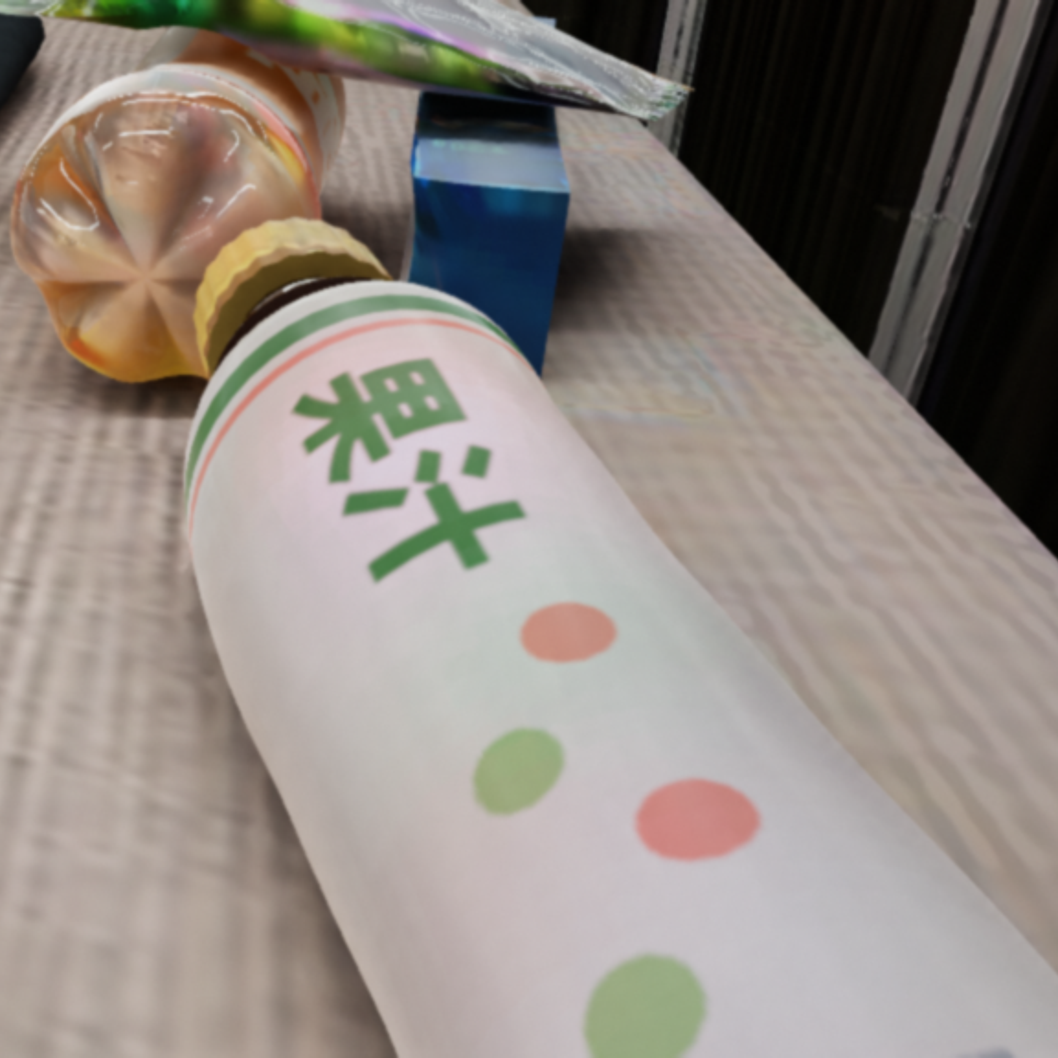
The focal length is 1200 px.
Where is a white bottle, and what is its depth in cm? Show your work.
Location: (388, 623)
Opposite edges: (360, 971), (747, 636)
Size in the image = sqrt((747 - 360)^2 + (971 - 636)^2) = 512 px
Actual size: about 5.3 cm
Distance = focal length * actual size / size in the image = 1200 * 5.3 / 512 = 12.4 cm
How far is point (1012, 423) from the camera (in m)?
0.663
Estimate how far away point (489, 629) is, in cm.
12.4
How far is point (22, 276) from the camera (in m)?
0.329
